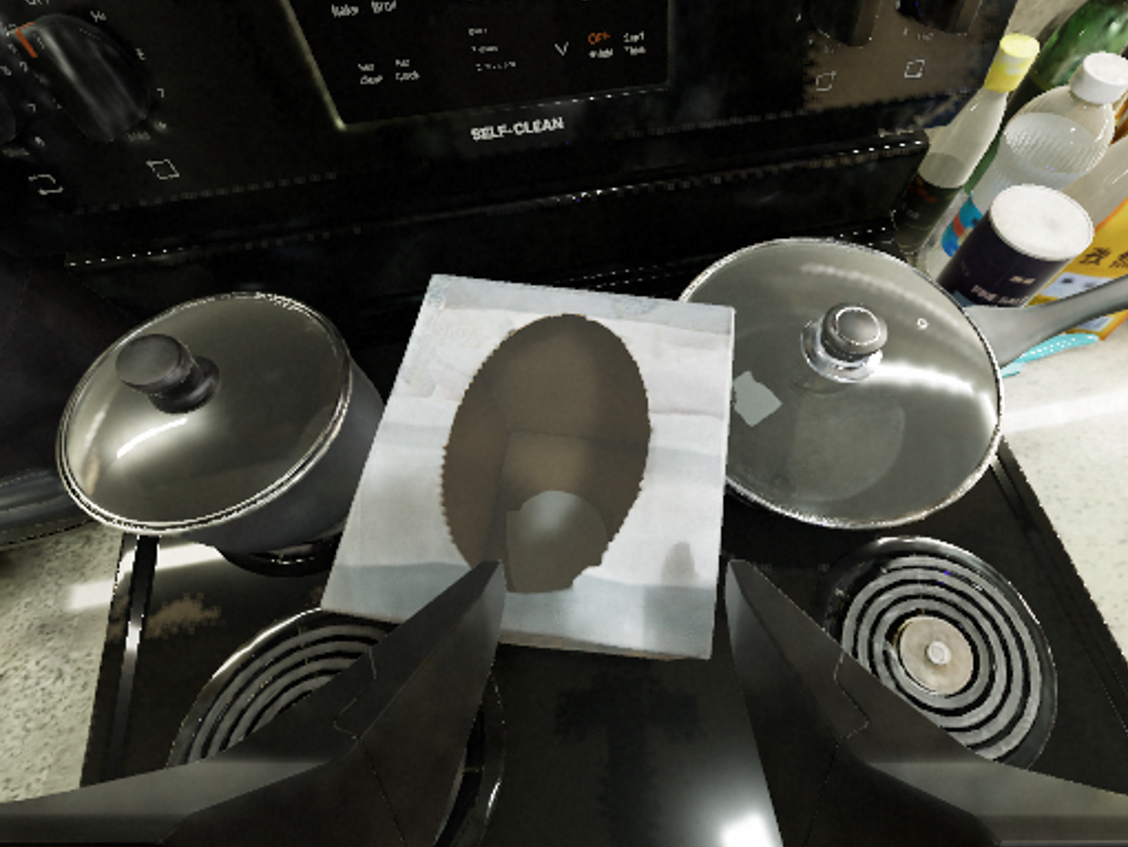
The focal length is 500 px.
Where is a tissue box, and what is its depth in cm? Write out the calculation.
Location: (474, 454)
Edges: (371, 447), (723, 486)
Size in the image = √((723 - 371)² + (486 - 447)²) = 354 px
Real size ≈ 11.1 cm
Depth = focal length · real size / size in the image = 500 · 11.1 / 354 = 15.7 cm
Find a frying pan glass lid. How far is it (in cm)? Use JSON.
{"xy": [850, 434], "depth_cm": 34.9}
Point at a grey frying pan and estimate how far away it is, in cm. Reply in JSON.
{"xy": [1029, 326], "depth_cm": 40.6}
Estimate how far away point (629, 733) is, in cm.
36.2
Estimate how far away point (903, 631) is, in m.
0.38
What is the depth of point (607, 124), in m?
0.37
